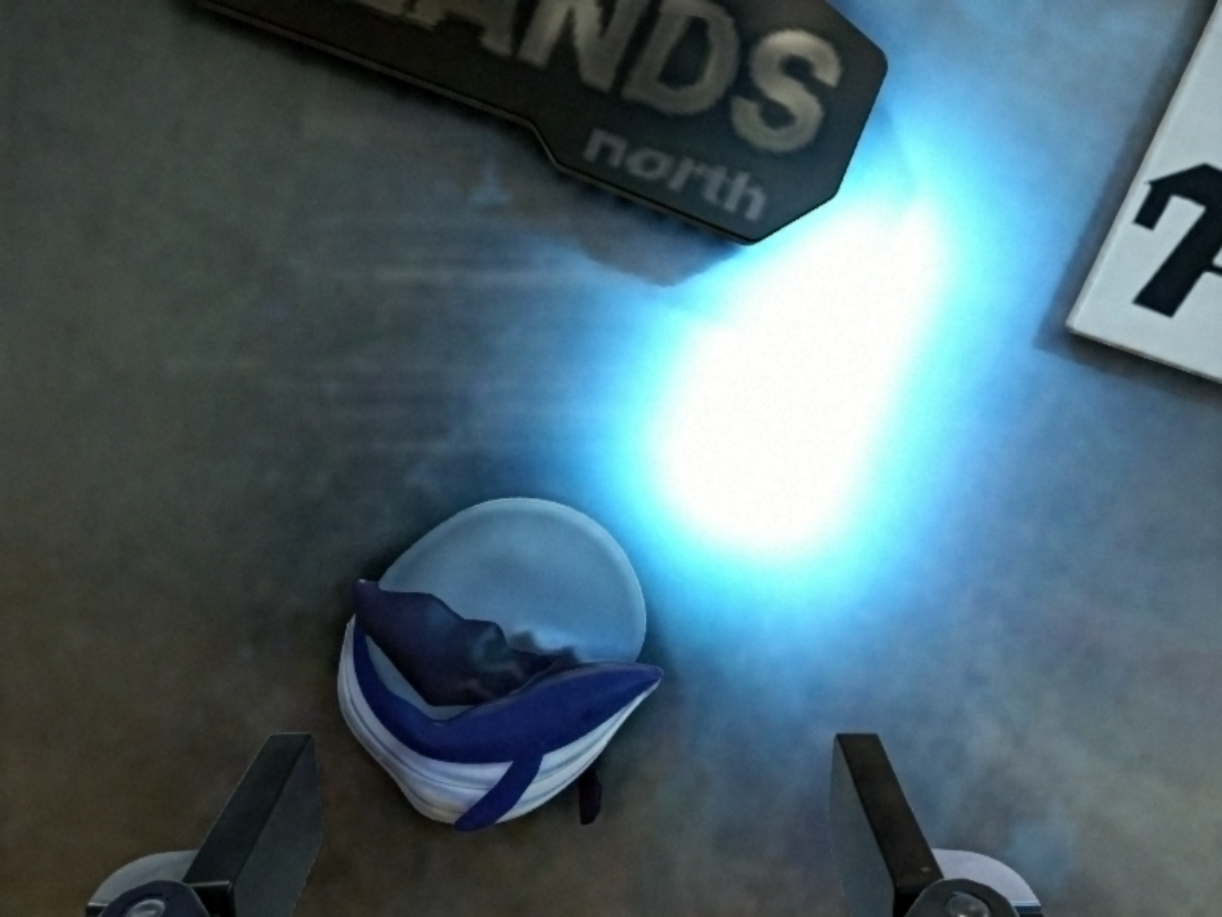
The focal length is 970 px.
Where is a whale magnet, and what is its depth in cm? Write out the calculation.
Pixel: (525, 624)
Opposite edges: (362, 746), (634, 572)
Size in pixels = √((634 - 362)² + (746 - 572)²) = 323 px
Actual size ≈ 6.9 cm
Distance = focal length · actual size / size in pixels = 970 · 6.9 / 323 = 20.7 cm
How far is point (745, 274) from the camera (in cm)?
20.8
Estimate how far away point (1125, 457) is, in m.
0.22
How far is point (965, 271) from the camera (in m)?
0.21
